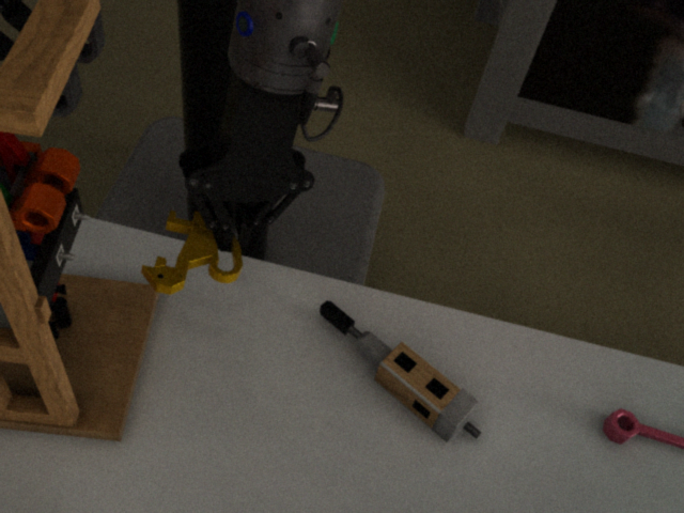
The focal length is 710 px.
Looking through the camera, the wooden block near [392, 375] is about 52 cm away.
In this image, the spot at pixel [335, 255] is behind the spot at pixel [234, 95] by roughly 79 cm.
The spot at pixel [11, 230] appears at a camera distance of 33 cm.
From the wooden block near [392, 375] to the spot at pixel [327, 224] it is 76 cm.
Of the spot at pixel [327, 224] and the spot at pixel [280, 168], the one sitting further away is the spot at pixel [327, 224].
Of the spot at pixel [115, 379] and the spot at pixel [162, 230], the one sitting further away is the spot at pixel [162, 230].
